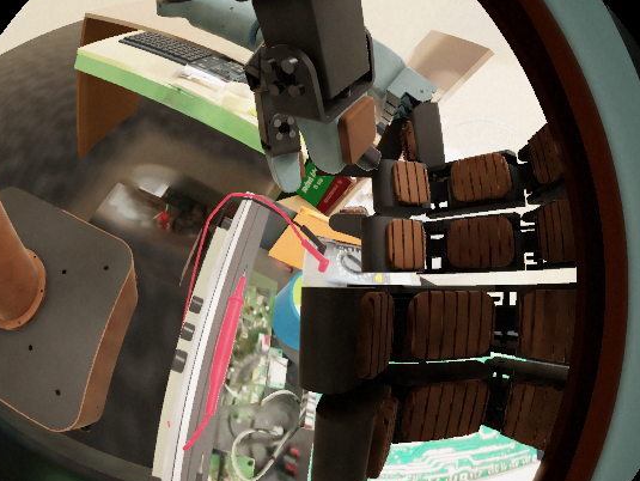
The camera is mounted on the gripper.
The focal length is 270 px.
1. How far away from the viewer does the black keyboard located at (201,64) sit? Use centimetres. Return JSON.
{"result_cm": 48.1}
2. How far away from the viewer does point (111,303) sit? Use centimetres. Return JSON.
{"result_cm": 43.0}
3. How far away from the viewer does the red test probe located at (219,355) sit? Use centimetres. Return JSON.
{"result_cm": 15.0}
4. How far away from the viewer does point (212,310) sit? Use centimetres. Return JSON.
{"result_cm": 17.9}
